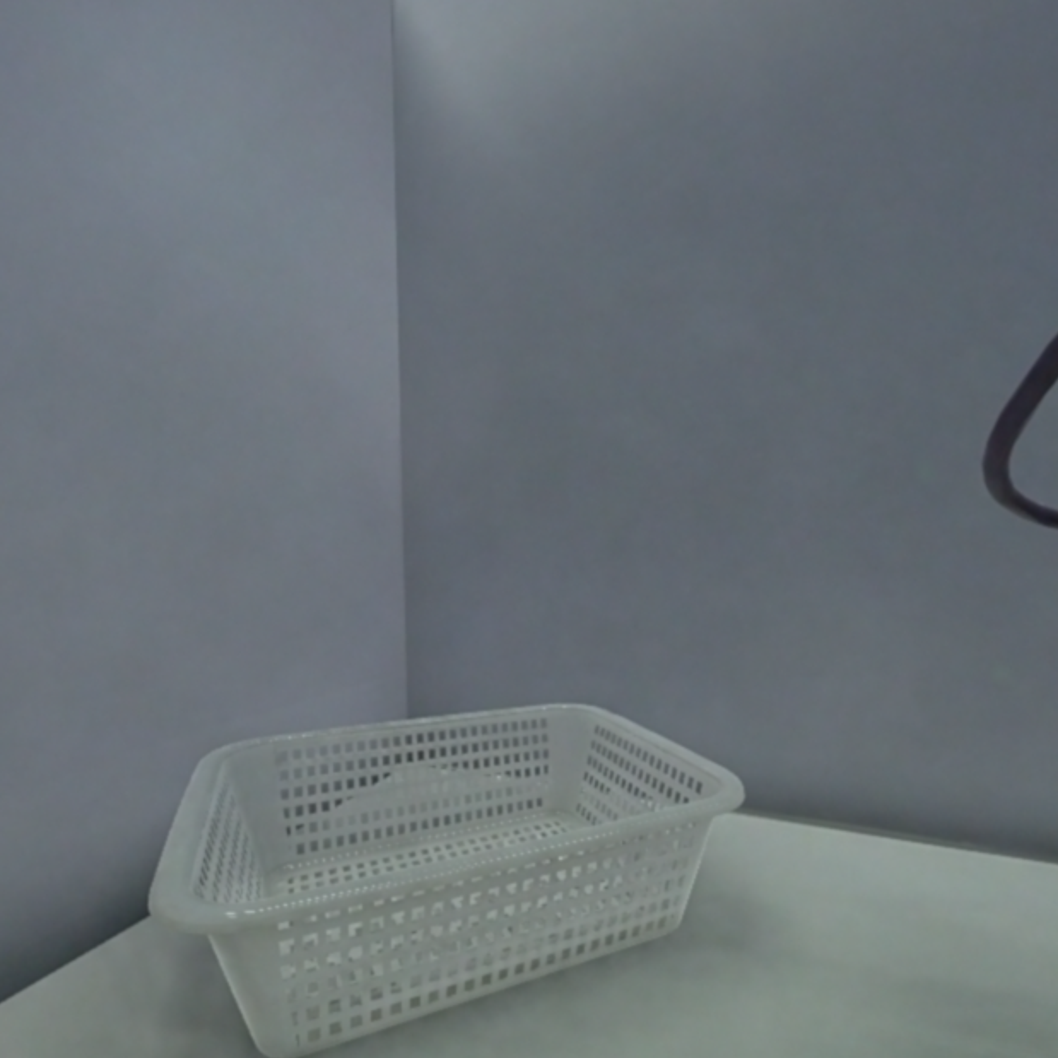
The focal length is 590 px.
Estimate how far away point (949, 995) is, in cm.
35.6
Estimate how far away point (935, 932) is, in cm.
41.6
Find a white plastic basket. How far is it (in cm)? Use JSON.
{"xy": [255, 973], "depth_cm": 28.1}
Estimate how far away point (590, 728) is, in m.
0.58
